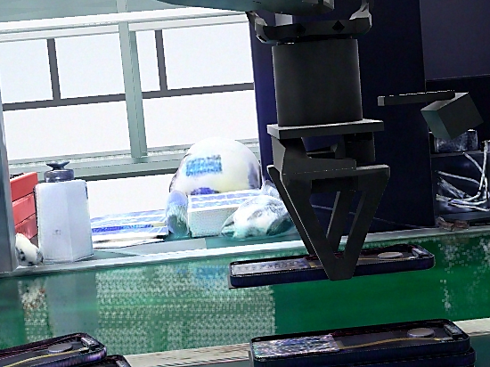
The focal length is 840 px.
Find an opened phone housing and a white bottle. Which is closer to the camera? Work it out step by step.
Opened phone housing: pixel (286, 272), depth ≈ 54.5 cm
White bottle: pixel (53, 223), depth ≈ 107.7 cm
Compare the depths: 54.5 < 107.7
Closer: opened phone housing
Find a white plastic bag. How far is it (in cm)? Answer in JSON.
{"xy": [200, 203], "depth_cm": 127.7}
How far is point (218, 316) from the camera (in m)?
0.751
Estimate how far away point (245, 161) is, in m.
1.411
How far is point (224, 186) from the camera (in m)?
1.396
